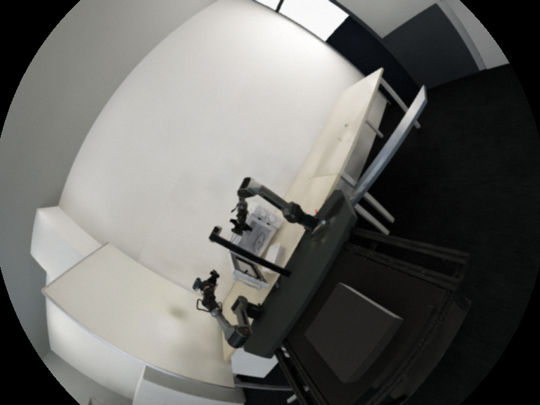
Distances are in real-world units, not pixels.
1. How far is pixel [400, 202] to pixel [167, 98]? Reply in plain English.
It's about 2.29 meters.
2. Which object has the greater depth, pixel [471, 226] or pixel [325, 107]? Reply in plain English.
Pixel [325, 107], it's more distant.
3. Relative to pixel [366, 171], how far back does pixel [167, 98] sit? Reply in plain English.
It's 0.33 meters deeper.
4. Pixel [241, 332] from pixel [366, 171], distance? Reply in plain English.
Somewhere around 1.10 meters.
5. Estimate the distance from the camera to pixel [183, 157]. Reply in plain English.
About 1.50 meters from the camera.
6. Give the depth of pixel [241, 332] relative to the camera. Reply in plain English.
Estimated at 0.65 meters.
